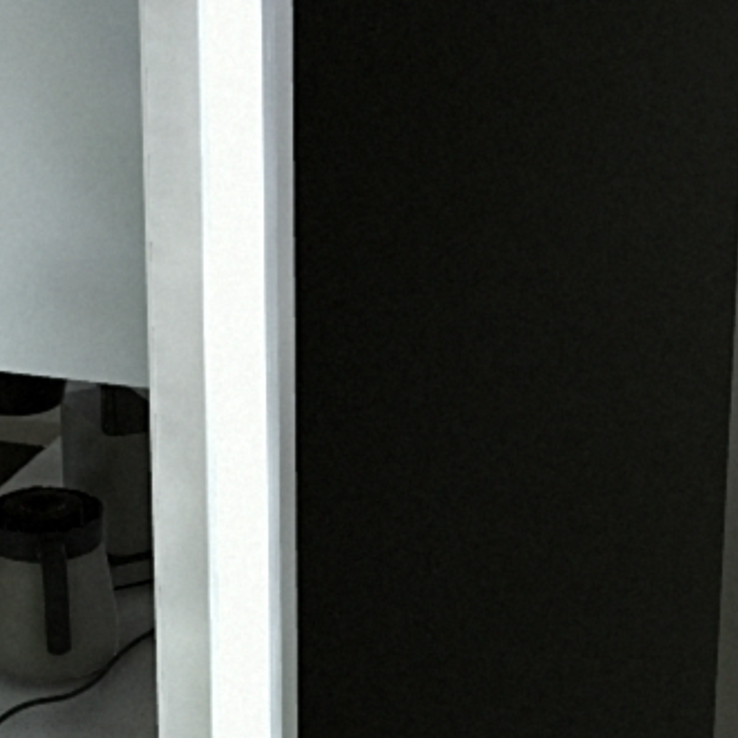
distance camera the surface at x=674, y=613
A rough figure will do.
About 3.9 m.

distance from the surface at x=133, y=21 to the carafe seen at x=70, y=598? A rough figure will do.
roughly 0.9 m

Checking: how far is the surface at x=493, y=86 from my camera right now? A rough figure will do.
The depth is 2.6 m.

how far apart the surface at x=19, y=224 and the surface at x=674, y=613
A rough figure will do.
Estimated: 1.8 m.

Please report the distance between the lens and the carafe seen at x=70, y=598. A rough figure will do.
Roughly 2.9 m from the viewpoint.

Which of the surface at x=19, y=224 and the surface at x=280, y=121 is at the front, depth-wise?
The surface at x=280, y=121 is the nearer one.

